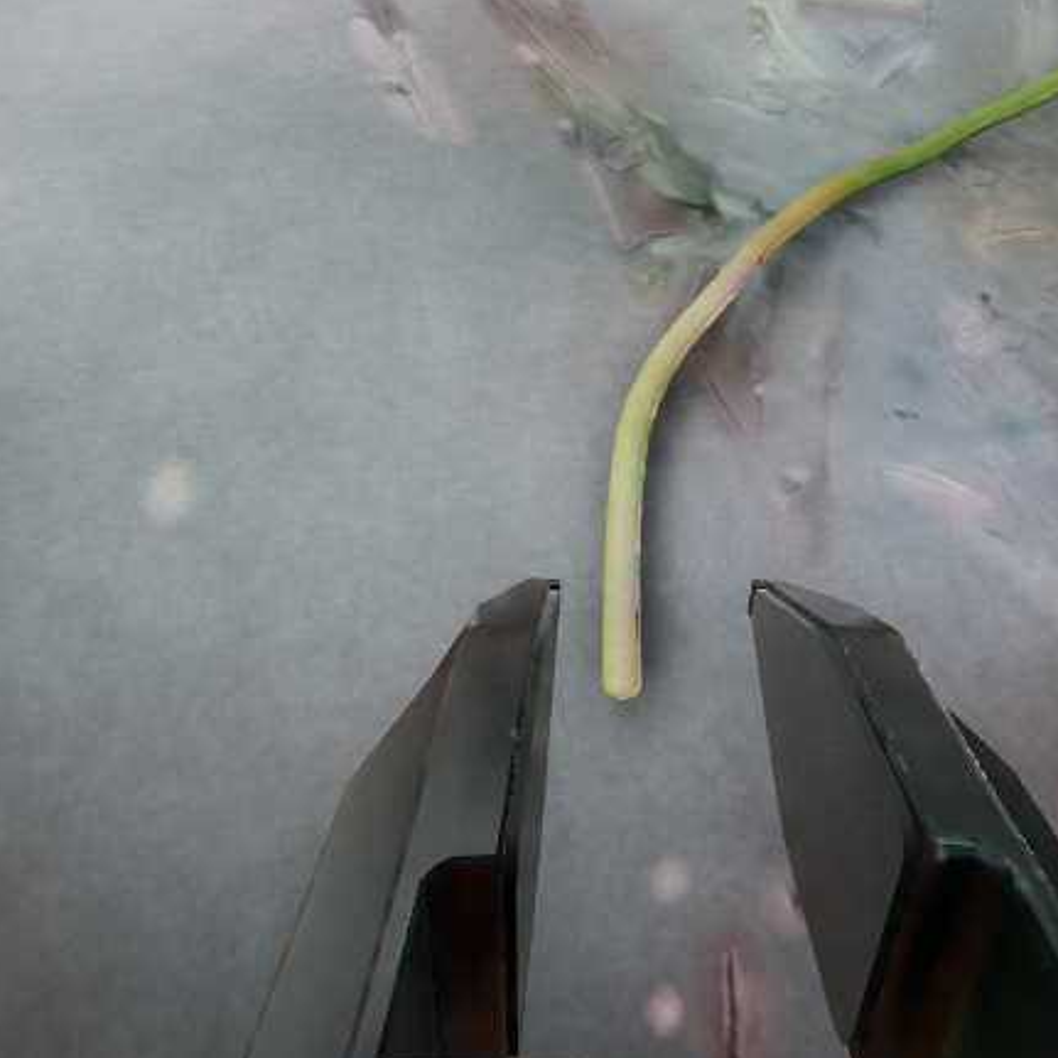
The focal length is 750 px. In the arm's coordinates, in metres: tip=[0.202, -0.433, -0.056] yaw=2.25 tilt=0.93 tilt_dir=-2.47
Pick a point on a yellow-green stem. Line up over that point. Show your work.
Yellow-green stem: pixel (624, 452)
Spot straight below the gripper: (640, 664)
Gap right in the picture ≈ -0.004 m
Gap up in the picture ≈ 0.043 m
Picture right, in the arm's axes = (cos(yaw), sin(yaw)) = (cos(2.25), sin(2.25)) = (-0.628, 0.778)
Picture up, in the arm's axes = (-sin(yaw), cos(yaw)) = (-0.778, -0.628)
Move = gap right × picture right + gap up × picture up = -0.004 × (-0.628, 0.778) + 0.043 × (-0.778, -0.628) = (-0.031, -0.030) m
Target = tip + move = (0.202, -0.433) + (-0.031, -0.030) = (0.171, -0.463) m
Distance to move = √((-0.031)² + (-0.030)²) = 0.043 m
Already lined up (within 0.02 m)? 0.043 ≥ 0.02, so no
